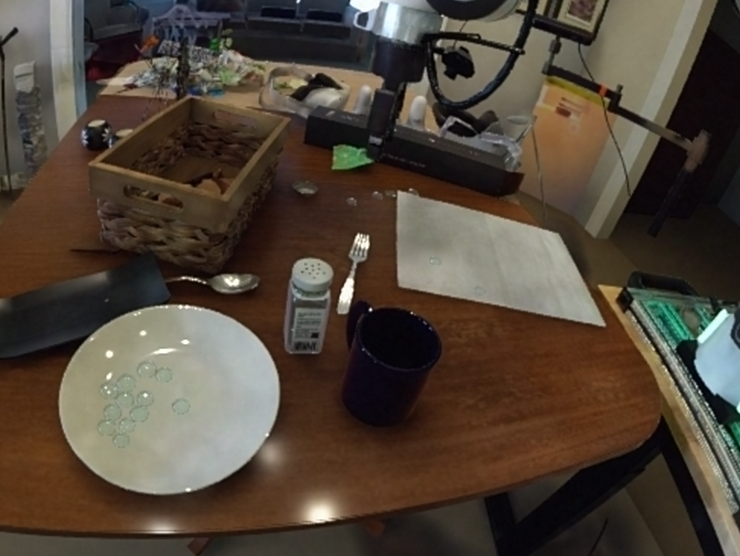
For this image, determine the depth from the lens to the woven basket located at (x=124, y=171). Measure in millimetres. I'd estimate 466 millimeters.
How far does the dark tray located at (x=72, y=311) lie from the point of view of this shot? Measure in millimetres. I'd say 440 millimeters.
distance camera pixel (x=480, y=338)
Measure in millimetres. Maybe 569 millimeters.
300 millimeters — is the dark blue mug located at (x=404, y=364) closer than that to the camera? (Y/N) N
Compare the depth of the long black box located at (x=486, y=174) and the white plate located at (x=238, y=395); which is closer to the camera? Looks like the white plate.
